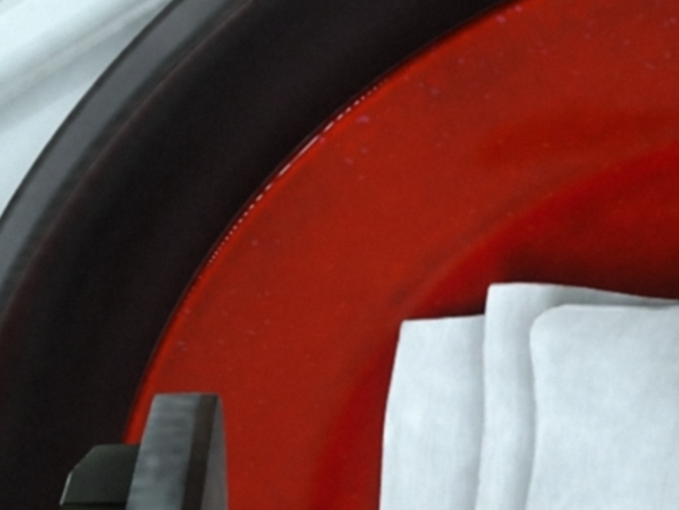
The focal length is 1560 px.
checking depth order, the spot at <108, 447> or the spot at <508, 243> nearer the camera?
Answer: the spot at <108, 447>
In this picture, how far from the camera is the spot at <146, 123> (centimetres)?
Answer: about 24.7 centimeters
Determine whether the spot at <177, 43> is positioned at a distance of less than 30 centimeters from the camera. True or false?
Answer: true
